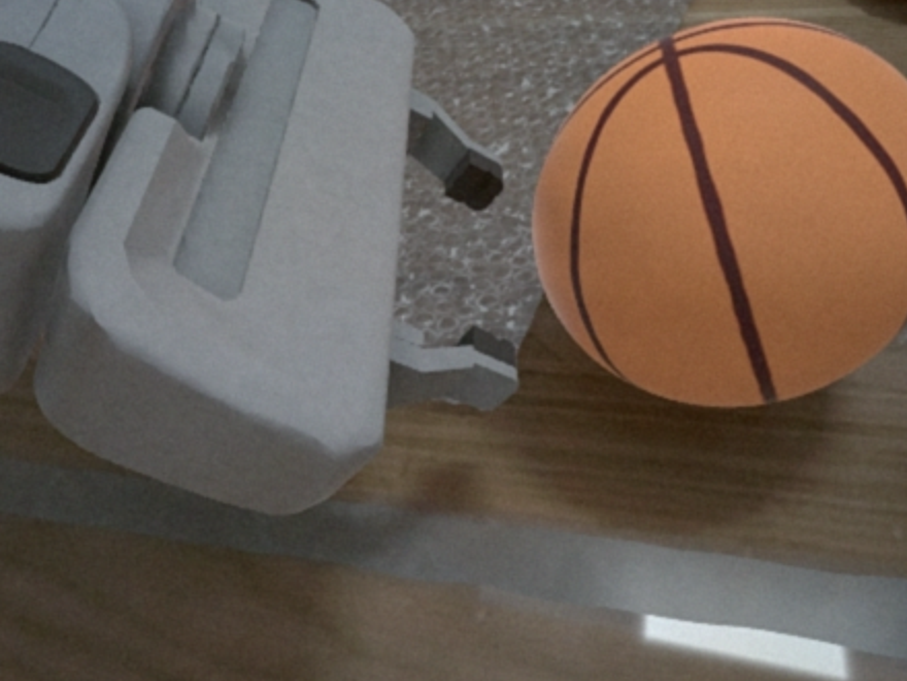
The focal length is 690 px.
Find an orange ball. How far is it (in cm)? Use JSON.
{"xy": [693, 199], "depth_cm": 16.6}
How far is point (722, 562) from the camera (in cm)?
20.5
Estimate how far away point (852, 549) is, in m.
0.202
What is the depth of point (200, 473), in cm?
15.1
